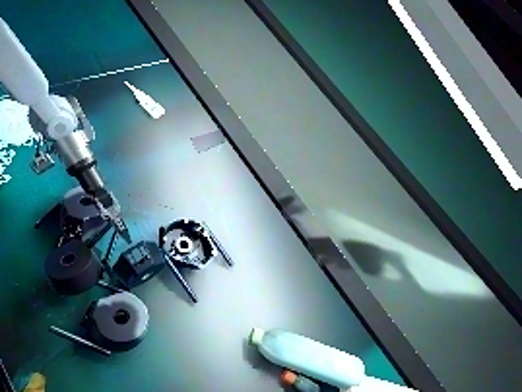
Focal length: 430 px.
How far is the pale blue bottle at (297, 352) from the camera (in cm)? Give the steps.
True size ≈ 25.3 cm
Opposite edges: (261, 339), (362, 377)
Apparent size = sqrt((362 - 261)^2 + (377 - 339)^2) = 108 px
Distance from the camera = focal length * true size / apparent size = 430 * 25.3 / 108 = 100.7 cm
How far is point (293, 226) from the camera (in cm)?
124.5
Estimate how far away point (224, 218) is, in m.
1.213
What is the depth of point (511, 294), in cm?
133.4
